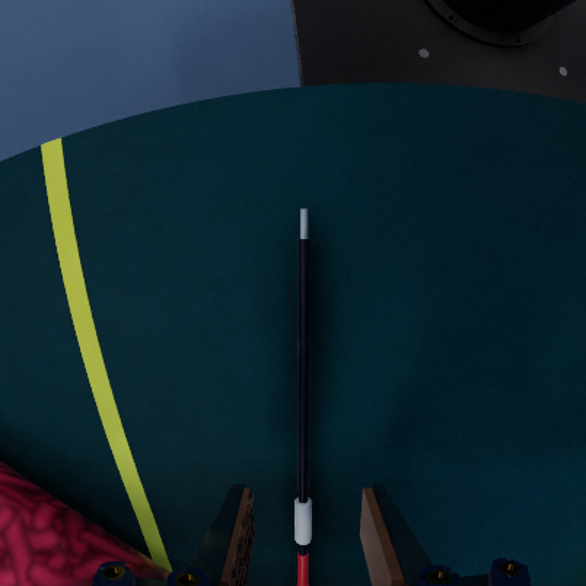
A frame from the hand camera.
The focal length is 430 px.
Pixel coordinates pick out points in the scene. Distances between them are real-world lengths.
- the spot at pixel 519,34 to the spot at pixel 324,43 dist: 245 mm
- the wire at 303,318 distance from viewpoint: 148 mm
- lens-to-spot at pixel 519,34 distance: 432 mm
- depth order the spot at pixel 328,452 vs the spot at pixel 442,582 - farther: the spot at pixel 328,452
- distance camera to the spot at pixel 343,174: 144 mm
- the spot at pixel 242,257 observed depth: 150 mm
